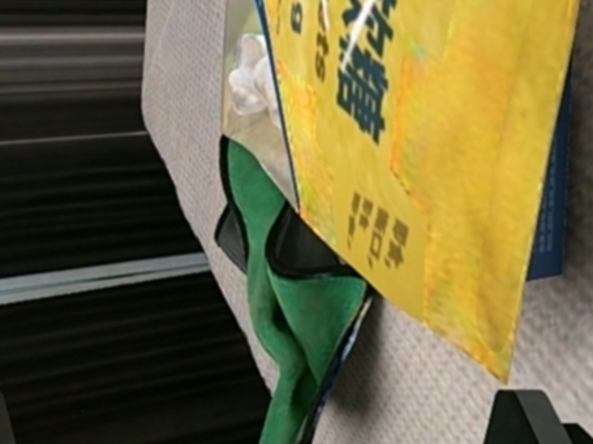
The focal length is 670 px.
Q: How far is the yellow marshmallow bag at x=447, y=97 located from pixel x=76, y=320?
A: 80.1 cm
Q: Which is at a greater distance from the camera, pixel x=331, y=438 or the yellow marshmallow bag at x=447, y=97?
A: pixel x=331, y=438
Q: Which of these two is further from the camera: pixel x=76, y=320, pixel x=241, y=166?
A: pixel x=76, y=320
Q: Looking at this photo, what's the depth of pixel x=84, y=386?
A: 82.3 cm
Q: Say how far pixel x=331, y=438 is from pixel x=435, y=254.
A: 29.0 cm
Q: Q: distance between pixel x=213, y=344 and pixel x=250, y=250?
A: 44.9 cm
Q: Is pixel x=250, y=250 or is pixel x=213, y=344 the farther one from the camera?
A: pixel x=213, y=344
